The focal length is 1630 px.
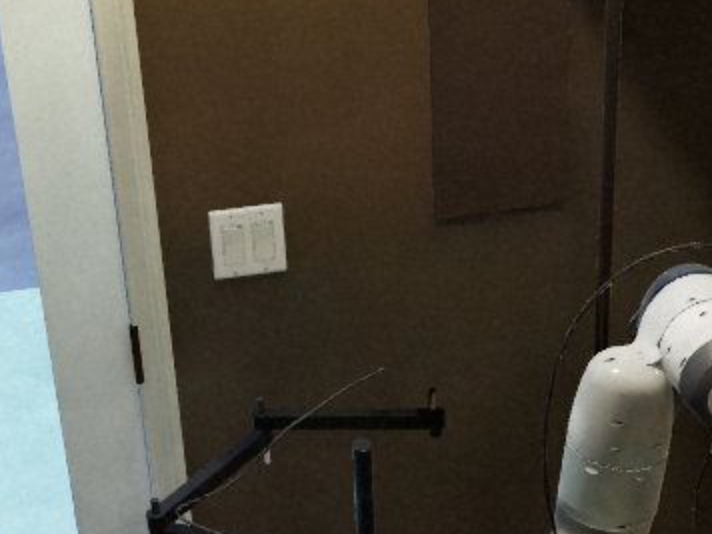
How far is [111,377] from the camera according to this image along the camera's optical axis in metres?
2.558

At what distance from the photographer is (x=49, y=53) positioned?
7.589ft

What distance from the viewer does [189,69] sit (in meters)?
2.369

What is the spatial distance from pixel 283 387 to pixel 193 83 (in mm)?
540

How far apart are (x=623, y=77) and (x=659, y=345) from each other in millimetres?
884

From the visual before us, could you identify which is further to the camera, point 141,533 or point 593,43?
point 141,533

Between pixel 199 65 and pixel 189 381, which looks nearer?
pixel 199 65

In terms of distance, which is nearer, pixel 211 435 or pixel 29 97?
pixel 29 97

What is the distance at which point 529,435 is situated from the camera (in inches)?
109.22

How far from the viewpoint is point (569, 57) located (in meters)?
2.484

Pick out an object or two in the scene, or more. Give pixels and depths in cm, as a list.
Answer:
- double light switch [217, 219]: 247.4 cm

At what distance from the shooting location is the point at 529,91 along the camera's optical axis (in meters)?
2.487

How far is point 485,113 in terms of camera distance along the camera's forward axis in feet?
8.163

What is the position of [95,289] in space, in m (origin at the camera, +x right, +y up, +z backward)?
(-0.398, -0.034, -2.486)

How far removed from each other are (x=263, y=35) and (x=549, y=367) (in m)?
0.764

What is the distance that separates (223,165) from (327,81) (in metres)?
0.199

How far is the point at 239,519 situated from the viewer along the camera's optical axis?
8.951ft

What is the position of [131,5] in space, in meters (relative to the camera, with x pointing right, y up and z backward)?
(-0.315, 0.366, -2.293)
